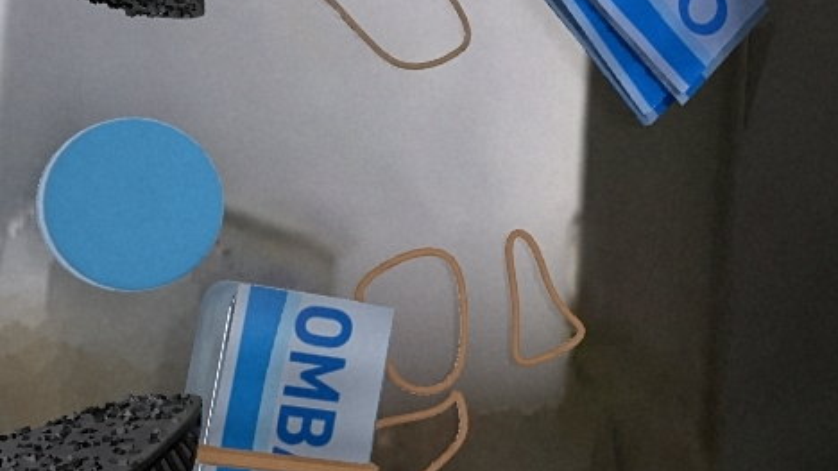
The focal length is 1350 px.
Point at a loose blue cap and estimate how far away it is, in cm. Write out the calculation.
Position in the image: (101, 210)
Opposite edges: (35, 205), (223, 205)
Size in the image = 223 - 35 = 188 px
True size: about 3.3 cm
Distance from the camera = focal length * true size / size in the image = 1350 * 3.3 / 188 = 23.7 cm
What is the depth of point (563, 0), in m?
0.29
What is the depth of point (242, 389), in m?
0.24
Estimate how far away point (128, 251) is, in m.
0.25
